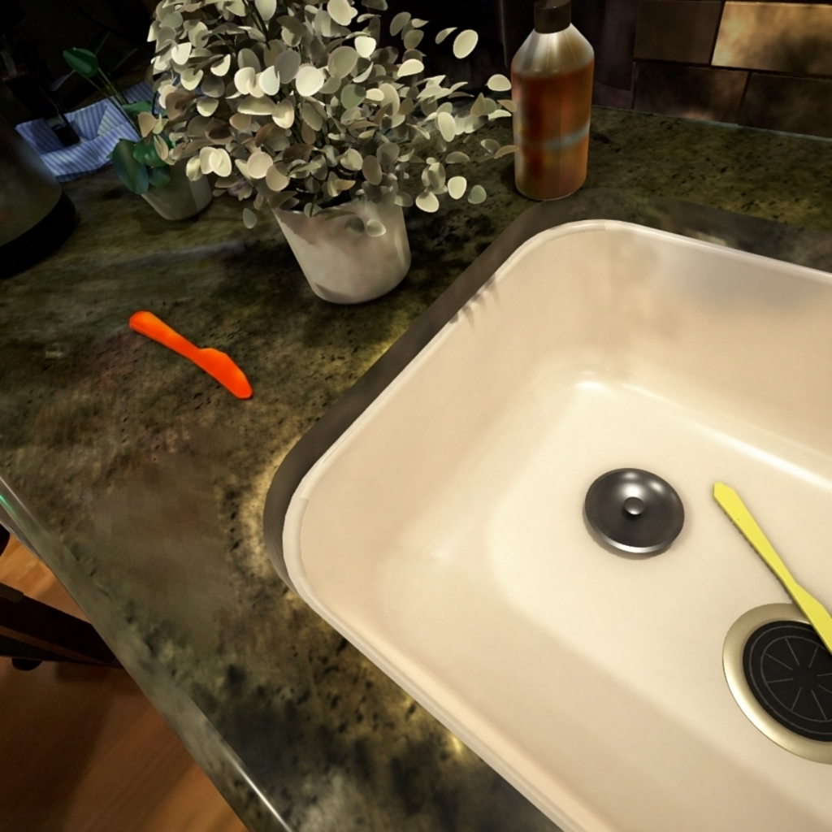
Input: What's the minimum gripper opening that fits around the sink strainer @ (626, 501), in cm? Number only.
Output: 8.8
Input: depth from camera for the soap bottle @ (563, 137)
(in cm) Number only.
Output: 42.8
